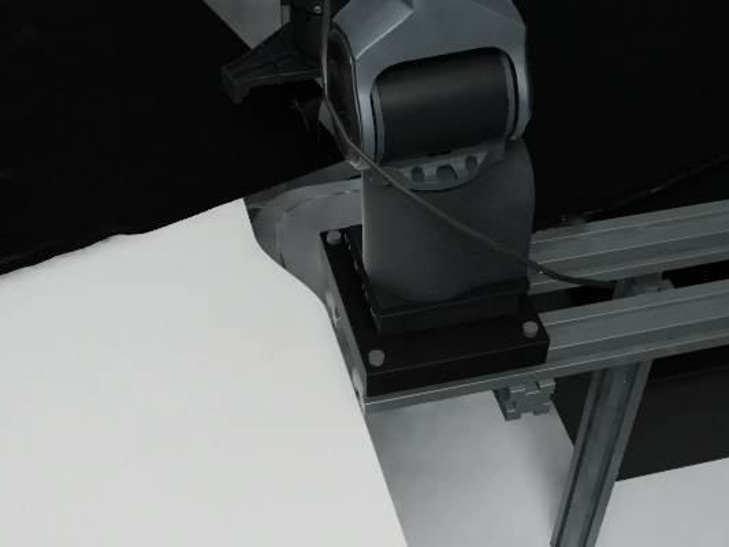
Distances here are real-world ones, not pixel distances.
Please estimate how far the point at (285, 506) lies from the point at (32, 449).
Approximately 15.7 centimetres
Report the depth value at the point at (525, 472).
Approximately 114.3 centimetres
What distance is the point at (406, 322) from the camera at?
Approximately 65.2 centimetres
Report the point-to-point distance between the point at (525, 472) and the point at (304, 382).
Approximately 50.1 centimetres
